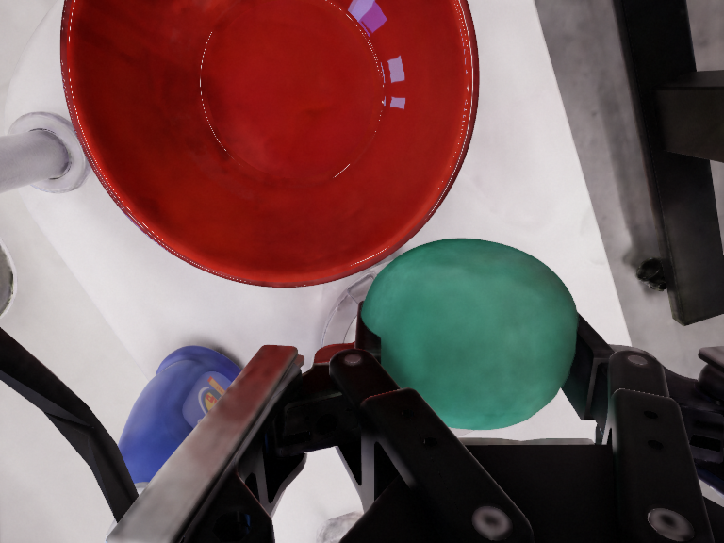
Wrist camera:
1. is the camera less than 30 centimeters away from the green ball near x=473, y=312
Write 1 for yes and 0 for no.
1
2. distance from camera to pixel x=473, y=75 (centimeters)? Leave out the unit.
18.0
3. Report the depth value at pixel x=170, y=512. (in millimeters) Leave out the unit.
73
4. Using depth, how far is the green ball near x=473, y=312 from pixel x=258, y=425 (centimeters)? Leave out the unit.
6.2
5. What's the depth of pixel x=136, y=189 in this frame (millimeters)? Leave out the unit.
205
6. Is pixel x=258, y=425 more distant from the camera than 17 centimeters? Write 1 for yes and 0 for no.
0
